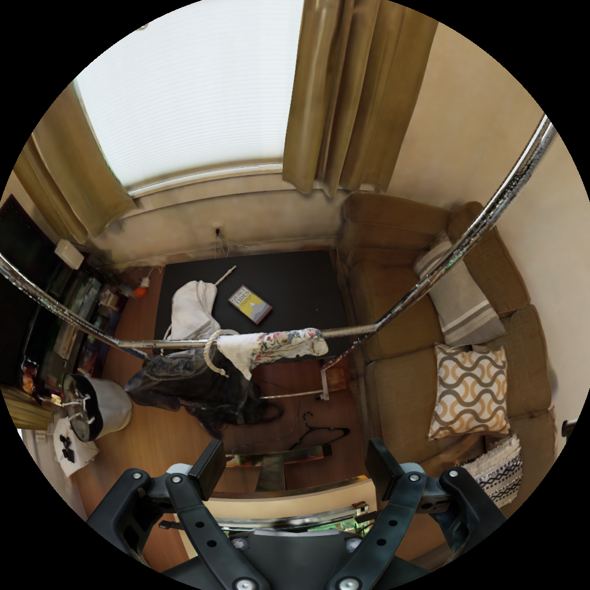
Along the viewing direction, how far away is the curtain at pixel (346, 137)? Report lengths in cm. 64.4
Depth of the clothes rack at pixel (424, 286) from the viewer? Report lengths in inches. 12.1
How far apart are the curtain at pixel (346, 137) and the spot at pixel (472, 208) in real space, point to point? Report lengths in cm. 86.1
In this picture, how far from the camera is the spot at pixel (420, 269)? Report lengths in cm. 108.8
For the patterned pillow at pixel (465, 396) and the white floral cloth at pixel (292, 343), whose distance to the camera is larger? patterned pillow
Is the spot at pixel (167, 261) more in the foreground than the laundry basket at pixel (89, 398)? No.
